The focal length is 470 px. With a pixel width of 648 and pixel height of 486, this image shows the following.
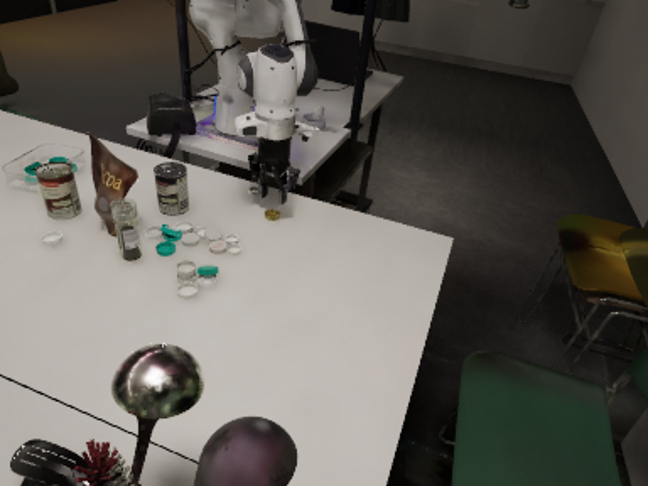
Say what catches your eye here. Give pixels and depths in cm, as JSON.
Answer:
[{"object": "black box", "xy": [183, 118], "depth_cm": 142.7}, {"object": "small clear jar", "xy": [130, 252], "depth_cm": 96.5}, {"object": "steel ladle", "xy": [179, 375], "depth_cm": 45.3}, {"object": "brown pouch", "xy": [118, 184], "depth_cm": 97.7}, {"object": "red dish brush", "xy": [98, 475], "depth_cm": 40.7}]

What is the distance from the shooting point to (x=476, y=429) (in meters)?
1.069

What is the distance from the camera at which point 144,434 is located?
1.441ft

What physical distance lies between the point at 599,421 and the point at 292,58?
110.6 cm

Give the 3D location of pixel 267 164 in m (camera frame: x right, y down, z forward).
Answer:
(-0.131, -0.183, 1.086)

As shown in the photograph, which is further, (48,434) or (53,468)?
(48,434)

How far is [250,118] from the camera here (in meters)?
1.011

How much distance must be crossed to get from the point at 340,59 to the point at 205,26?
804 mm

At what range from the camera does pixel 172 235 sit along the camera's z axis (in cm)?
103.8

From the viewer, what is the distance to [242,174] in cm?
153.9

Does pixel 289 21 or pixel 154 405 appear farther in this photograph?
pixel 289 21

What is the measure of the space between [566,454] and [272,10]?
1327 mm

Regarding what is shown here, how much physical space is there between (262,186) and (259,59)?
30.2 centimetres

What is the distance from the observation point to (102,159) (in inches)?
39.81

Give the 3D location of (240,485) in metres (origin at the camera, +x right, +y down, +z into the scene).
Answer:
(-0.068, 0.197, 0.382)

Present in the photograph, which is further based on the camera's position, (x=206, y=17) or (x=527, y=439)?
(x=206, y=17)

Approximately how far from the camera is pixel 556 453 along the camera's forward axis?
1.043 metres

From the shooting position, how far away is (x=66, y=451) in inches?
22.50
